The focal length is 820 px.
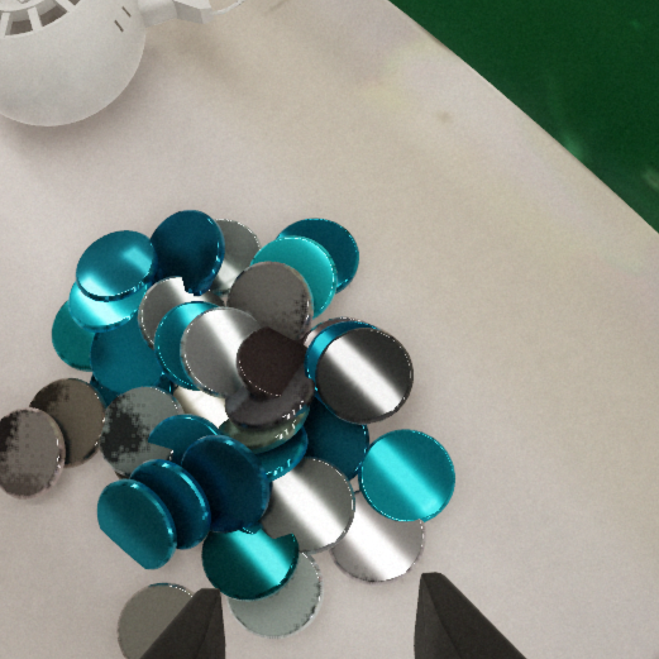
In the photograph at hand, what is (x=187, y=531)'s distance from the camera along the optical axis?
217 mm

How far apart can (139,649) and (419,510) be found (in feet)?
0.284

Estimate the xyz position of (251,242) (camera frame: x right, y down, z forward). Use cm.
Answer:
(-2.4, -2.7, 25.3)

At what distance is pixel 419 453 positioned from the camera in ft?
0.741

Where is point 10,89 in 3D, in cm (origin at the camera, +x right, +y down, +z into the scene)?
(-9.9, -7.8, 23.8)

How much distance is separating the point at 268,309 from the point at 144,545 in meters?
0.078

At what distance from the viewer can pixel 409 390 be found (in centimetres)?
22.4

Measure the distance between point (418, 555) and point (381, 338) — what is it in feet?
0.201

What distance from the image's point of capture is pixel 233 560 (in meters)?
0.214

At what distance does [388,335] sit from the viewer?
0.751 feet

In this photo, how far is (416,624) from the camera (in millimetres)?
110

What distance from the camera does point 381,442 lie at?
0.227 meters

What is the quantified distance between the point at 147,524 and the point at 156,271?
7.9cm

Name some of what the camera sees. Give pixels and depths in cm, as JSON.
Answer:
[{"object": "white housing", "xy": [55, 53], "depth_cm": 23.2}, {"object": "mirror disc", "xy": [401, 491], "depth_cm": 22.1}]

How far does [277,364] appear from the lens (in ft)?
0.763
